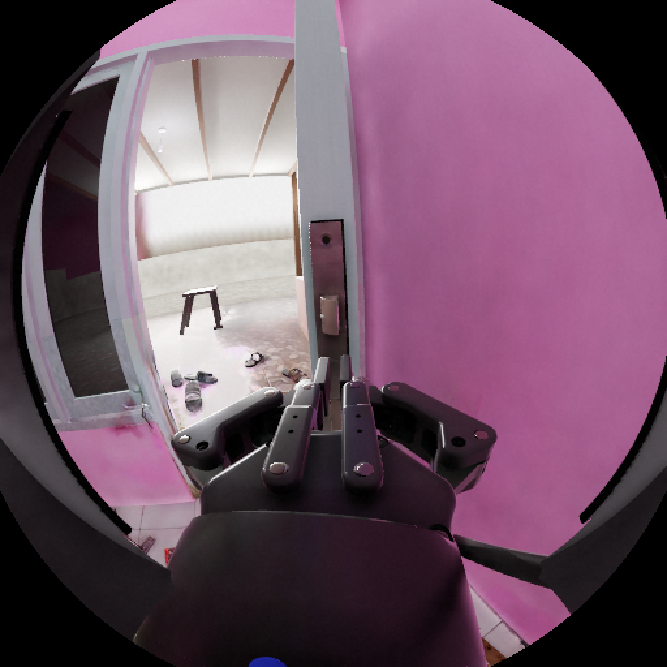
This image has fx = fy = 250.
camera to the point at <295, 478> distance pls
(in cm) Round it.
About 7 cm
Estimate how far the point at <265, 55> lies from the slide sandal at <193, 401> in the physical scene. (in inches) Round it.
About 69 in
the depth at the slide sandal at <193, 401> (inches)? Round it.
About 46 in
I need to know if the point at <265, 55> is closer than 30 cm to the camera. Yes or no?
No
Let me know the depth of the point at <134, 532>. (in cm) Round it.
About 65 cm
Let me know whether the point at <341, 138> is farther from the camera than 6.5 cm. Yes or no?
Yes
